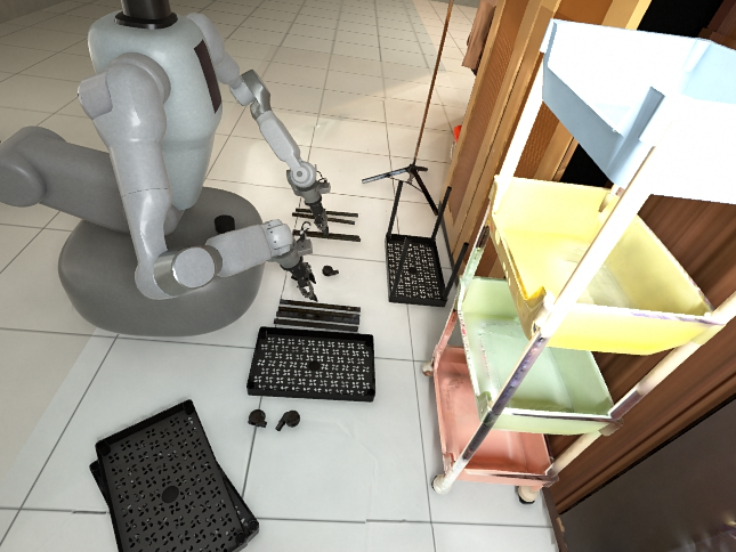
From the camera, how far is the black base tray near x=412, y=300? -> ~57.7 inches
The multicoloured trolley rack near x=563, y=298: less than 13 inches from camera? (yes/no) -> no
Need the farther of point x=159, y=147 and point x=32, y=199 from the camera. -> point x=32, y=199
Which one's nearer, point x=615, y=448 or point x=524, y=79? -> point x=615, y=448
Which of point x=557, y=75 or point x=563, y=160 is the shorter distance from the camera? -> point x=557, y=75
